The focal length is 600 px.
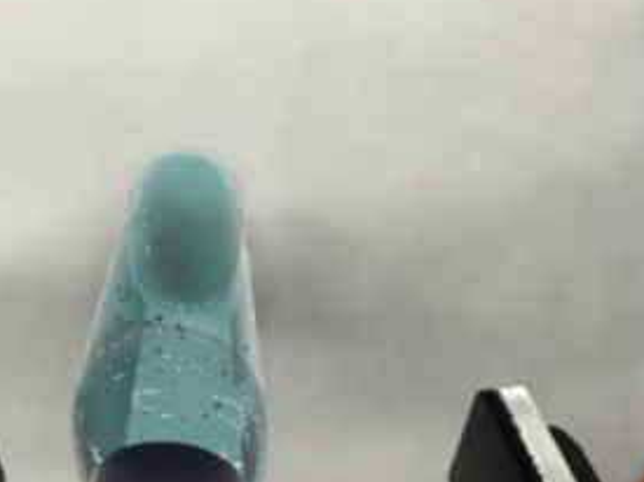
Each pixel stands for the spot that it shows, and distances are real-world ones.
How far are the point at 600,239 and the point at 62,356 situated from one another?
0.179 m

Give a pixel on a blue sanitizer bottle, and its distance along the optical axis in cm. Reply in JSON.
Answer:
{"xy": [197, 394], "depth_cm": 7.9}

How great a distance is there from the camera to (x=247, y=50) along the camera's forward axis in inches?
5.55

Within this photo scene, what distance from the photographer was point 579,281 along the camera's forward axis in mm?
194

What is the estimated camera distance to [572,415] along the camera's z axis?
227 millimetres

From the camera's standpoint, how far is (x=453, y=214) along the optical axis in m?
0.173

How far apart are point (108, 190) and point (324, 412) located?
0.345 feet

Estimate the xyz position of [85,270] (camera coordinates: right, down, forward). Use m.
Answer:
(-0.067, 0.009, 0.161)

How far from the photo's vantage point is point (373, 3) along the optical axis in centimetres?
14.1

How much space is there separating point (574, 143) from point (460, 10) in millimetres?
56

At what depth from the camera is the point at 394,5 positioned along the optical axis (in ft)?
0.466

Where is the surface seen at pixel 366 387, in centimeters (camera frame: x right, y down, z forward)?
(1.6, 4.9, 19.8)

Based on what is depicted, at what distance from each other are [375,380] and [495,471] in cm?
12.1

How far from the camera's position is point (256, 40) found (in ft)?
0.460

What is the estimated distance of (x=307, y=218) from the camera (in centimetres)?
16.5
